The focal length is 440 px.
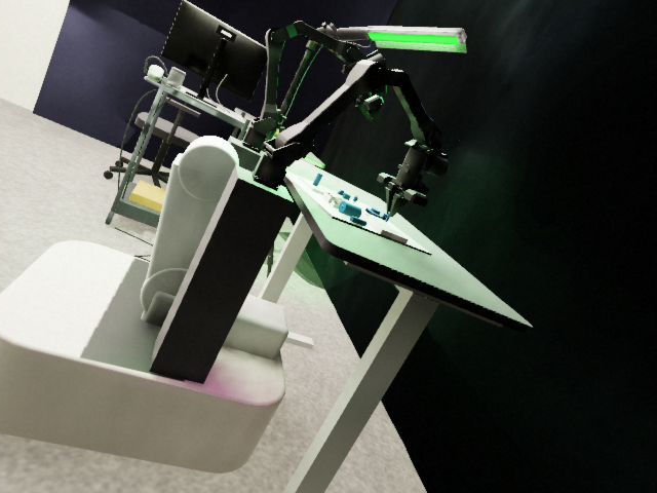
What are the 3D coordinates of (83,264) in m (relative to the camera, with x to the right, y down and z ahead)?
(-0.775, 0.057, 1.453)

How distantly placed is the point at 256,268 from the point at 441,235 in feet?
4.324

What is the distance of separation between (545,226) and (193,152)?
1.264 m

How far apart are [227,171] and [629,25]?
5.210 ft

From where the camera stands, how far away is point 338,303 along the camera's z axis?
2.933m

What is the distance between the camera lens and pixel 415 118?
45.92 inches

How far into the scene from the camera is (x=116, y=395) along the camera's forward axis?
44.29 inches

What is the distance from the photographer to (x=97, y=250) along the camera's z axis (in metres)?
1.575

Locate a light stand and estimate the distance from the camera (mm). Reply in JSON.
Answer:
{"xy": [439, 38], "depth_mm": 1511}

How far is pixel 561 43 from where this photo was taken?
6.250 ft

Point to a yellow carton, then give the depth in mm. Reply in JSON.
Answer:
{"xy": [154, 201], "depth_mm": 2575}

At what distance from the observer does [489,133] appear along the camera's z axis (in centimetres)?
214.0

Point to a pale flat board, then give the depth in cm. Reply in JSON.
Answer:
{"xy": [331, 197], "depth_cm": 123.7}

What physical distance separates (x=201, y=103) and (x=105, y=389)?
5.537 ft

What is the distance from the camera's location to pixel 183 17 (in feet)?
7.645

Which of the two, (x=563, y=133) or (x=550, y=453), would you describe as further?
(x=563, y=133)

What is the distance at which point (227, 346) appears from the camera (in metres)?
1.405

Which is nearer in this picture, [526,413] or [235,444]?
[235,444]

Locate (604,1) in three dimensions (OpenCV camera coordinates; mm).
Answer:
(1133, -1007, 1759)
